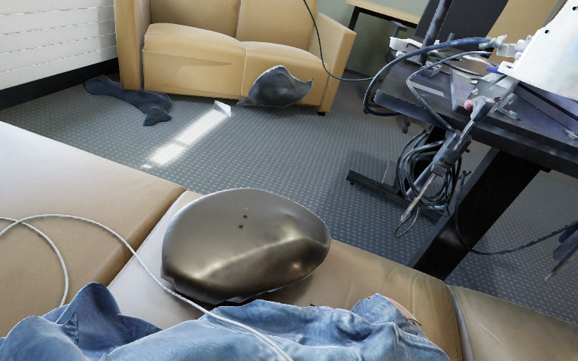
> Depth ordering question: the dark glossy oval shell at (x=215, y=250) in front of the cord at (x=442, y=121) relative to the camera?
yes
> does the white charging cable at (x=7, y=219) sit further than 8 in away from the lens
yes
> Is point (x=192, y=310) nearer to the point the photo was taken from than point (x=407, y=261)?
yes
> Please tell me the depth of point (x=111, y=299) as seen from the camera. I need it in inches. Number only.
14.1
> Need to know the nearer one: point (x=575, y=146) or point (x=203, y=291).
point (x=203, y=291)
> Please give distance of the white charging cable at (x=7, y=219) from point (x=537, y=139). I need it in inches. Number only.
33.6
